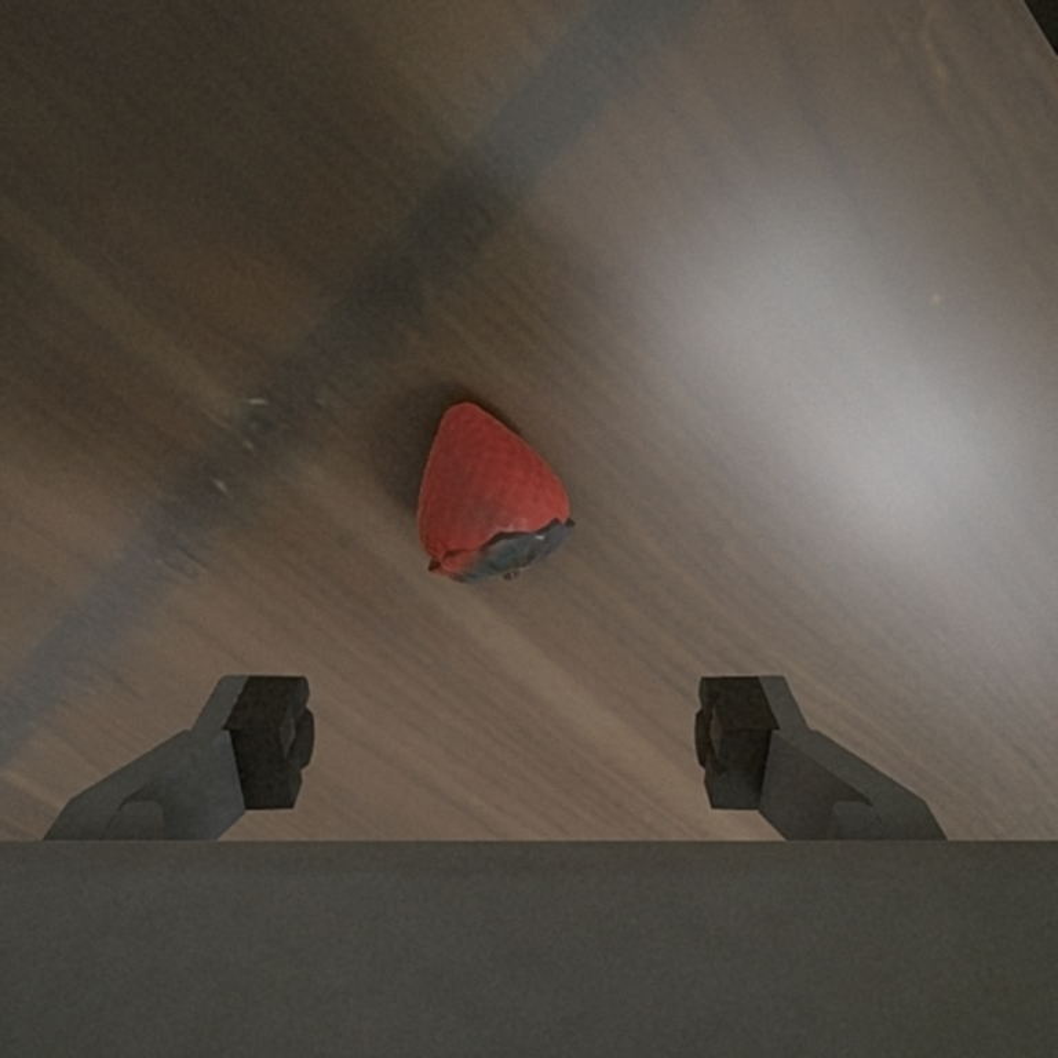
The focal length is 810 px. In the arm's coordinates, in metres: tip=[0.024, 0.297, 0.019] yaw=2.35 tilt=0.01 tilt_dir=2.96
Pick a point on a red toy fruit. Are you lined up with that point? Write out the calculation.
Red toy fruit: at (474, 474)
Spot straight below the gripper: (509, 546)
Gap right in the image ≈ -0.009 m
Gap up in the image ≈ 0.016 m
Image right, in the arm's axes = (cos(yaw), sin(yaw)) = (cos(2.35), sin(2.35)) = (-0.703, 0.711)
Image up, in the arm's axes = (-sin(yaw), cos(yaw)) = (-0.711, -0.703)
Move = gap right × image right + gap up × image up = -0.009 × (-0.703, 0.711) + 0.016 × (-0.711, -0.703) = (-0.005, -0.018) m
Target = tip + move = (0.024, 0.297) + (-0.005, -0.018) = (0.019, 0.279) m
Distance to move = √((-0.005)² + (-0.018)²) = 0.019 m
Lined up (within 0.02 m)? 0.019 < 0.02, so yes
